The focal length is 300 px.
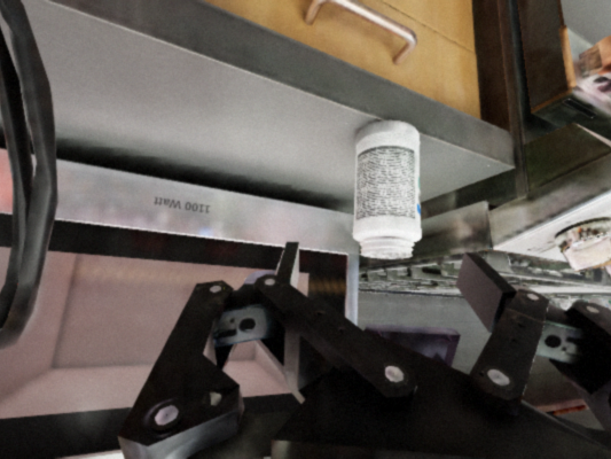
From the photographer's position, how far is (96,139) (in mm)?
309

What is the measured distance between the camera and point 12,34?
0.08 meters

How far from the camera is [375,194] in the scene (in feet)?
0.72

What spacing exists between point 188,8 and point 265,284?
181mm

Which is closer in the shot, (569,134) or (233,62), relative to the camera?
(233,62)

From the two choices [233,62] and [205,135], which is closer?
[233,62]

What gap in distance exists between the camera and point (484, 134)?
282mm

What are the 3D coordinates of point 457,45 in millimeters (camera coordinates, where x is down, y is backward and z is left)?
(-215, -342, -179)

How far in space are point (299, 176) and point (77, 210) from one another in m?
0.22

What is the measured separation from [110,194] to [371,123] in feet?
0.84

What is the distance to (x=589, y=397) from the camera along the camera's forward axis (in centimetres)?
9.5

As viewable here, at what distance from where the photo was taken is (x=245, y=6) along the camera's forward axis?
24.3 centimetres

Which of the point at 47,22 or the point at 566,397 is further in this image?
the point at 566,397

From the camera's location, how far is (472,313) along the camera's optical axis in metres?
1.05

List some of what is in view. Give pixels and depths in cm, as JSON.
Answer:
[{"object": "stove grate", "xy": [415, 277], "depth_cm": 43.0}, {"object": "stove knob", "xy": [588, 243], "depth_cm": 25.7}, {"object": "white bottle", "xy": [383, 176], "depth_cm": 22.1}]

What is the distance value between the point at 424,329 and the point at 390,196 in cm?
13.4

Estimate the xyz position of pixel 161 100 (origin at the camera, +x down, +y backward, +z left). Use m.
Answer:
(-0.096, -0.237, 0.106)

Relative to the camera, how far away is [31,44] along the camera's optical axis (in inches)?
3.15
